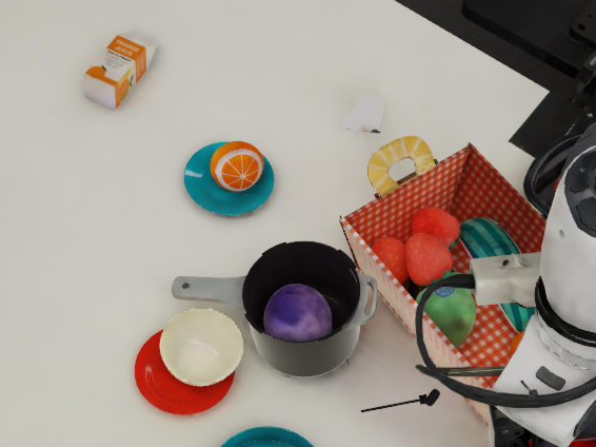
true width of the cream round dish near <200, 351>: 79 mm
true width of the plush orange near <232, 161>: 57 mm
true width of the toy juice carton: 54 mm
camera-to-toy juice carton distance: 1300 mm
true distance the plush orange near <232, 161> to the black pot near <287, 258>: 139 mm
